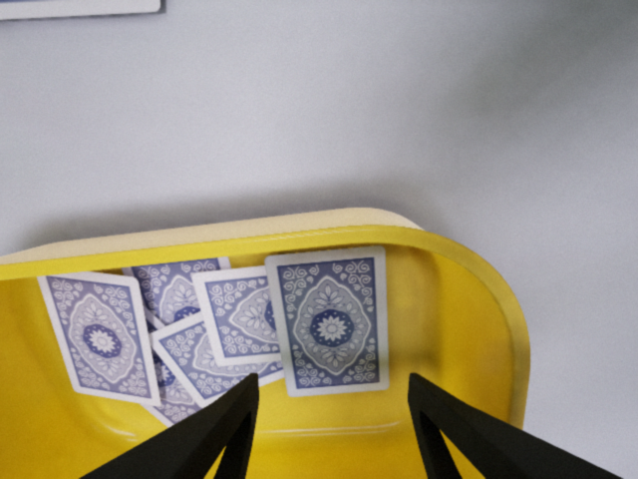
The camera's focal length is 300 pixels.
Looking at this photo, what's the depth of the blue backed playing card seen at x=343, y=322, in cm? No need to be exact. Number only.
15
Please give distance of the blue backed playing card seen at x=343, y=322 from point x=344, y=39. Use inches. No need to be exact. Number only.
5
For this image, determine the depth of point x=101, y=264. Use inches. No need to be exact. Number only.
4
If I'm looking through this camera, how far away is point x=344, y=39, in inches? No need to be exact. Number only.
5
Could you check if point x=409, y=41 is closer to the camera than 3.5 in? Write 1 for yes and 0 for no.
0
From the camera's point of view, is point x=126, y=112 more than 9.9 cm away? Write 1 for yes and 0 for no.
1
